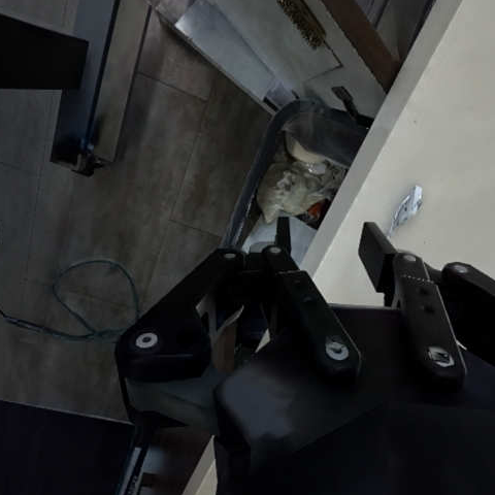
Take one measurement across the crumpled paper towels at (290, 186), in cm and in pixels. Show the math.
Real size ≈ 15.7 cm
Edges: (256, 198), (318, 178)
Apparent size = √((318 − 256)² + (198 − 178)²) = 65 px
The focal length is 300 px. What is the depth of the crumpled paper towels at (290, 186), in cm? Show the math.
Depth = focal length × real size ÷ apparent size = 300 × 15.7 ÷ 65 = 72.5 cm
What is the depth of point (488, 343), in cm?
10.7
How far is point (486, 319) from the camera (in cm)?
11.5
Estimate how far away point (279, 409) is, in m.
0.064
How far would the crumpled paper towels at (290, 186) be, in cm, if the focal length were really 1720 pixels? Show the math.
Depth = focal length × real size ÷ apparent size = 1720 × 15.7 ÷ 65 = 415.4 cm
